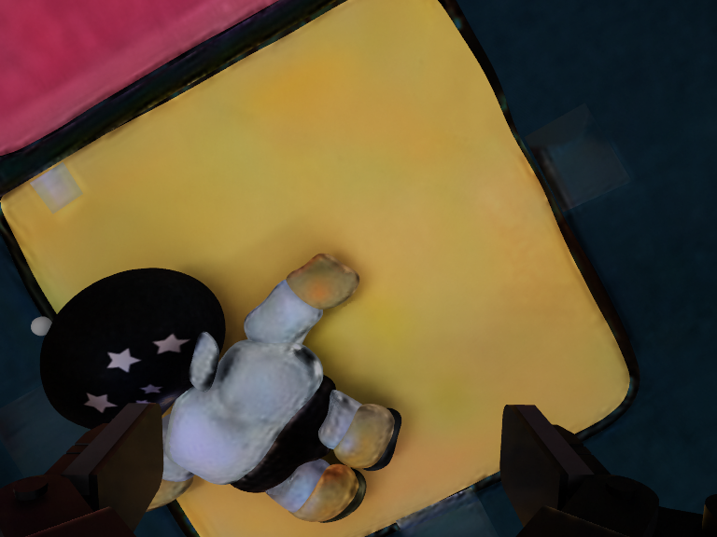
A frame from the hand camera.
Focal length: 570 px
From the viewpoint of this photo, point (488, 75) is 32 cm away.
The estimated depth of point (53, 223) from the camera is 33 cm.
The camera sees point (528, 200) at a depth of 33 cm.
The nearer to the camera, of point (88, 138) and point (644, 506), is point (644, 506).
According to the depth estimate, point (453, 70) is 32 cm from the camera.
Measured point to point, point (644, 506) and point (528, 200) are 25 cm apart.
